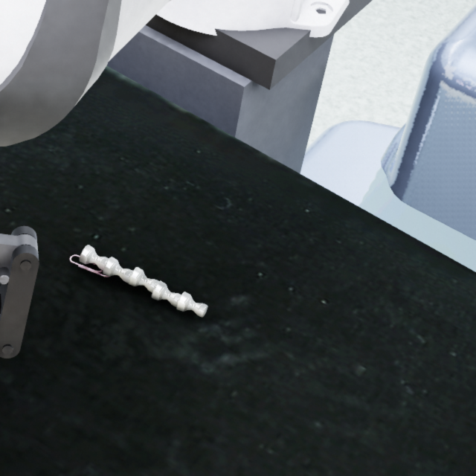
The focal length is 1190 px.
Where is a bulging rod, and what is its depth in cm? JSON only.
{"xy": [88, 257], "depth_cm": 68.2}
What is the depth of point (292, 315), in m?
0.689
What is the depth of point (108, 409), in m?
0.624
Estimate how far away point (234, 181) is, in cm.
76.3
